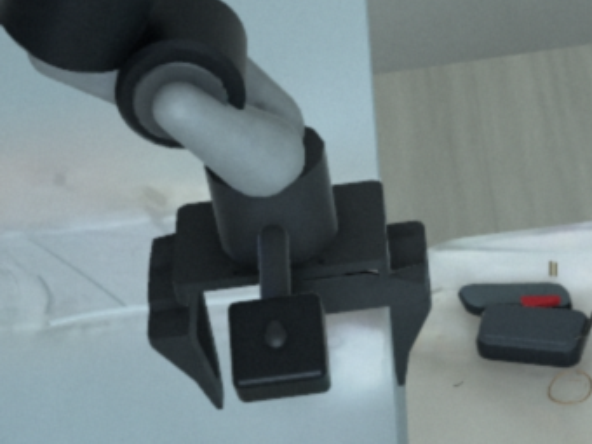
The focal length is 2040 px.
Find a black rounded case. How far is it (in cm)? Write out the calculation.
Pixel: (549, 345)
Edge pixels: (477, 332), (588, 339)
Apparent span = √((588 − 477)² + (339 − 332)²) = 111 px
True span ≈ 6.7 cm
Depth = focal length × true span / apparent span = 2040 × 6.7 / 111 = 123.1 cm
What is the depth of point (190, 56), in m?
0.894
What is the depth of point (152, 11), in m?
0.899
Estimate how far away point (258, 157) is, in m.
0.917
